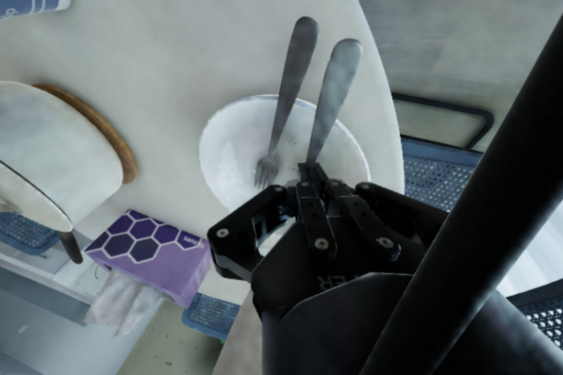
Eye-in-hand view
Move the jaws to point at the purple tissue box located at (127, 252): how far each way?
Left: 34.0 cm, then down: 25.3 cm
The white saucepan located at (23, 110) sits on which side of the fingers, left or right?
Left
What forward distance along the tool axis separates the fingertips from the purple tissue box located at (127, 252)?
Around 14.1 cm
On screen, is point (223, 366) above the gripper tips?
No
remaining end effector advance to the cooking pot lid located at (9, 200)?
Around 8.4 cm
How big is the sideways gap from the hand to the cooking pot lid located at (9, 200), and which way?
Left: 40.8 cm
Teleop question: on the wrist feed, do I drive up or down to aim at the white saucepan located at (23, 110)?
Up
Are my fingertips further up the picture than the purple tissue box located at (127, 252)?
Yes
